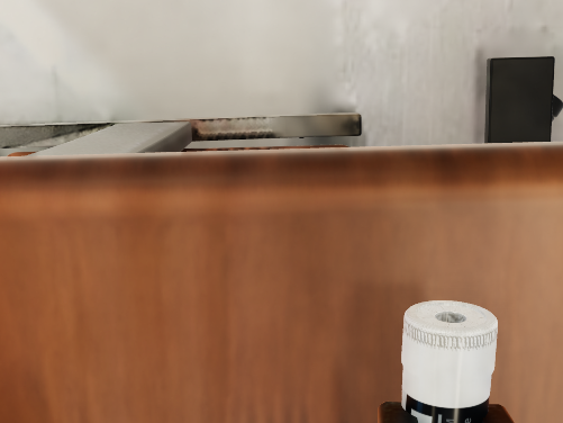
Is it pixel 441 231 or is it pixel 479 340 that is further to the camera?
pixel 441 231

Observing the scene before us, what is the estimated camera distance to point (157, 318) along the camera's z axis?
0.636 ft

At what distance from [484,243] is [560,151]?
0.029 metres

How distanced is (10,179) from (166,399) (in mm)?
66

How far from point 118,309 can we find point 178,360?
1.9 centimetres

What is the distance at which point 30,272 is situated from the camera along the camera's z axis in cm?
19.2

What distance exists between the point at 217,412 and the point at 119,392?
0.082 feet

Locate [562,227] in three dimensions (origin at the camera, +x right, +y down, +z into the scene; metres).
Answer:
(0.067, 0.004, 0.189)

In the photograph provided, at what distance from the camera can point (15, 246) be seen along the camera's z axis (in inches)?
7.51

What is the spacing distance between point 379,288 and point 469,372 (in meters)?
0.047

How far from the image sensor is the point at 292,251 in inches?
7.49

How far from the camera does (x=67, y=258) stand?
0.191 m

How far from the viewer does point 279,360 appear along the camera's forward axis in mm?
196

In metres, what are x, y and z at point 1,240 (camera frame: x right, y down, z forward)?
(-0.067, 0.007, 0.191)

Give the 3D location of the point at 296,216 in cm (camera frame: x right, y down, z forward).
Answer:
(0.3, 0.1, 18.9)

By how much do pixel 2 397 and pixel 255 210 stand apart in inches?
3.14

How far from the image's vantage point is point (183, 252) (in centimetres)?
19.1

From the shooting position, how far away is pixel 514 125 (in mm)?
900

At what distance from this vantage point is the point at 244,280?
192 millimetres

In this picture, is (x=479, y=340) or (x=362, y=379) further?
(x=362, y=379)
